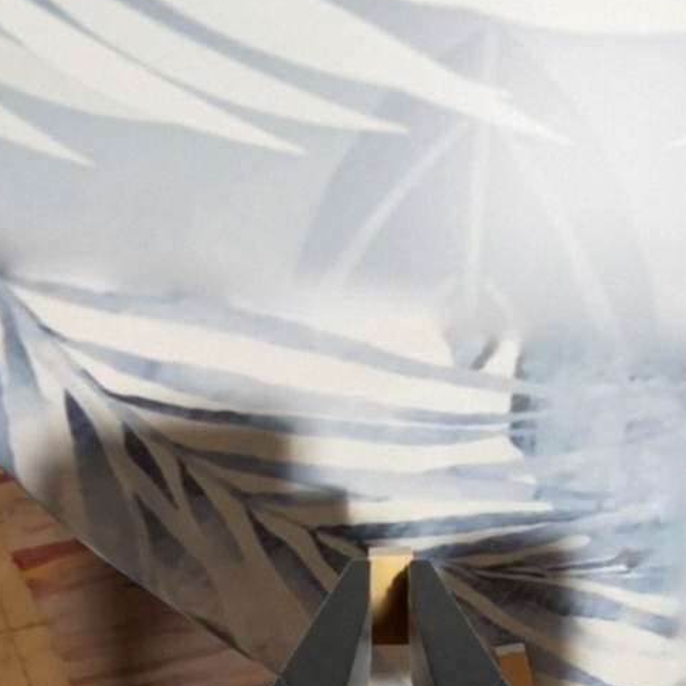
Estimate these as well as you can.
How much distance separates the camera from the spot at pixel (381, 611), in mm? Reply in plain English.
Roughly 126 millimeters from the viewpoint.

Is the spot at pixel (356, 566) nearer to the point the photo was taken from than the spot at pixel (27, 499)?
yep

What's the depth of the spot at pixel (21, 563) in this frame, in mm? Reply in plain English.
That's 1076 millimeters.

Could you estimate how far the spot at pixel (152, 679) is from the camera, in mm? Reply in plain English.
Estimated at 1090 millimeters.

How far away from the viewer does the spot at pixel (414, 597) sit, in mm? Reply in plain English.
Roughly 112 millimeters.

